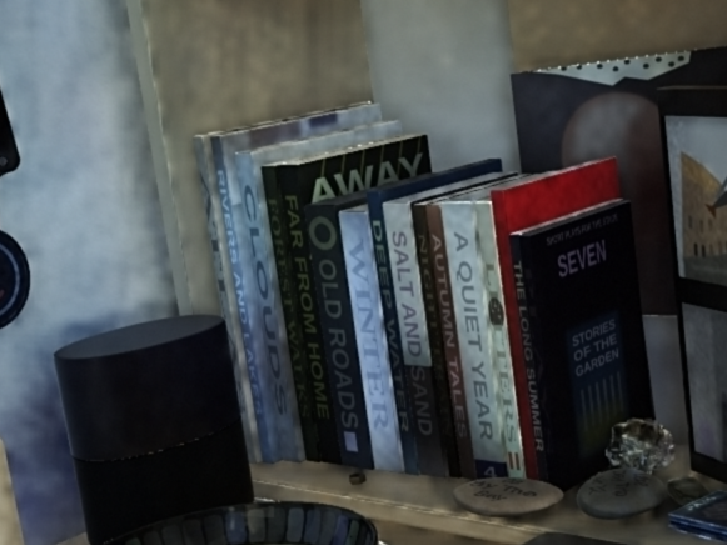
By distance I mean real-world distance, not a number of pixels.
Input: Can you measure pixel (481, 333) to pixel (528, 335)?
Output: 4 cm
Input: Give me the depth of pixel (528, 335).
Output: 109 cm
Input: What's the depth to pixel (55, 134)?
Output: 129 cm
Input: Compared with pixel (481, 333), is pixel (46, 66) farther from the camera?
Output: yes
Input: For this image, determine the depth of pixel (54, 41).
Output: 129 cm
